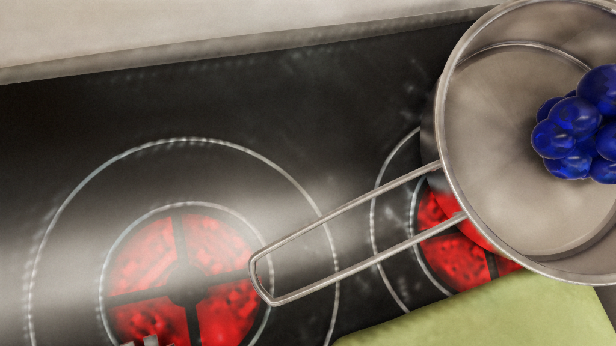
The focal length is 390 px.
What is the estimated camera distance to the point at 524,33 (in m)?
0.159

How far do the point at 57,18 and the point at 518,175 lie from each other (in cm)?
19.1

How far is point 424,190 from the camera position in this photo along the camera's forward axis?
0.504 ft

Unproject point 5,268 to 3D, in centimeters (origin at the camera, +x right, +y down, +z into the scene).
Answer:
(-10.4, 3.3, 13.6)

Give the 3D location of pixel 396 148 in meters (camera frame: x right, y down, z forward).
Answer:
(0.035, -0.010, 0.155)

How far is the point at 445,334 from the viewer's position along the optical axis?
0.466 feet

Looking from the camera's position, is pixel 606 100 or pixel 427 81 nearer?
pixel 606 100

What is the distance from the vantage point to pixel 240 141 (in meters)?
0.149

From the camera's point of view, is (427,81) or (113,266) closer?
(113,266)

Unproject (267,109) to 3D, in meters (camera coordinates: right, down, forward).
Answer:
(-0.016, -0.025, 0.152)

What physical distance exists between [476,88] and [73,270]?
16.7 centimetres

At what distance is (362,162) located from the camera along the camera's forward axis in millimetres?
153

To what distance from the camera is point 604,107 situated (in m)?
0.131

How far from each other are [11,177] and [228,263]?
0.083 metres

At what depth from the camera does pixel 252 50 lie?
15.4 cm

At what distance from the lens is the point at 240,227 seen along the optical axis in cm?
14.5

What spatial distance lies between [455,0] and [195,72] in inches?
4.51

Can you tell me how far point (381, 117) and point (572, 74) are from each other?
84mm

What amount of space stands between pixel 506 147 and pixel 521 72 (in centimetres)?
3.3

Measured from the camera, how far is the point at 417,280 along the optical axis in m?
0.149
